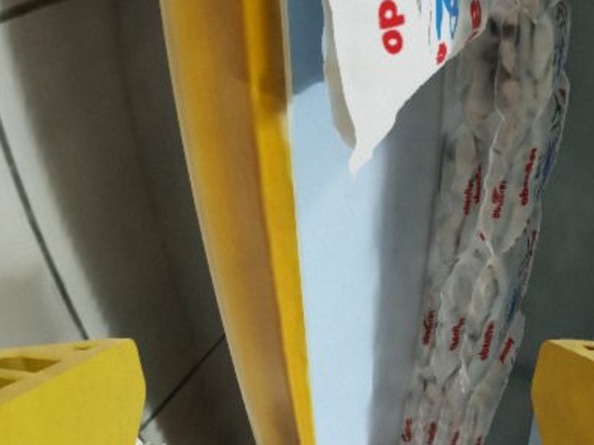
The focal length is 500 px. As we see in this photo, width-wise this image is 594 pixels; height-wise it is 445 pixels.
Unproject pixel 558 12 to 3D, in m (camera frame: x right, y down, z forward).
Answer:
(0.238, -0.194, 0.387)

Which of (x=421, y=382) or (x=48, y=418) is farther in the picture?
(x=421, y=382)

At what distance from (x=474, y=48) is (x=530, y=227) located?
0.901ft

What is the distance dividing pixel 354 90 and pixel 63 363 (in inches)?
5.16

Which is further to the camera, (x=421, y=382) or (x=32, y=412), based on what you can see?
(x=421, y=382)

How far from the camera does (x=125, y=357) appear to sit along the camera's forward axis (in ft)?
0.292

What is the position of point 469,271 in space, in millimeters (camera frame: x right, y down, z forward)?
(185, 53, 514)

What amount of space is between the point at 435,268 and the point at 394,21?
39.9cm

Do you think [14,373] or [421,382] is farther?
[421,382]

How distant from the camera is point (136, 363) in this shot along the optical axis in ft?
0.309

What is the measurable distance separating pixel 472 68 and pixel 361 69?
0.838 feet

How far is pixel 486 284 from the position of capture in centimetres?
46.9

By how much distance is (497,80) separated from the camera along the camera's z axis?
376 millimetres

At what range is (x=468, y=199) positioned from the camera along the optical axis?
45.1 centimetres

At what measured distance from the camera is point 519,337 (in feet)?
2.268

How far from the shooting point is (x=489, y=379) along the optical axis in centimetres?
61.2

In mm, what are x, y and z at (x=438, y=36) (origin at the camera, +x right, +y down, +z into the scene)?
(65, -87, 217)

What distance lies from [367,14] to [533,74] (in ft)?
0.815

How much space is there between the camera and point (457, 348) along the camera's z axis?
549 mm

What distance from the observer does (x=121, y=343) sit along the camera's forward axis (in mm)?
87

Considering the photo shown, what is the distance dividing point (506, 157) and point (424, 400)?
0.367 m
